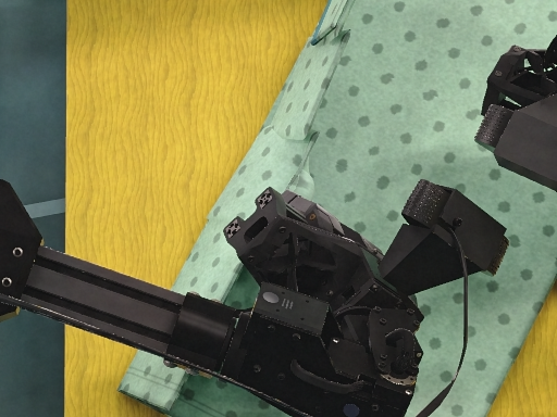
(1) how far away is the surface at column 267, row 66 from the surface at column 106, row 134
1: 0.2 feet
2: 0.4 feet
Solution: 2
(2) How much distance separates the camera from the surface at column 106, row 134?
1: 9.1 feet
2: 5.3 feet
3: 15.6 feet
4: 3.1 feet
Solution: 2
(3) As seen in the photo, which lies farther from the camera: the surface at column 267, row 66 or the surface at column 286, row 303?
1: the surface at column 267, row 66
2: the surface at column 286, row 303
Solution: 1
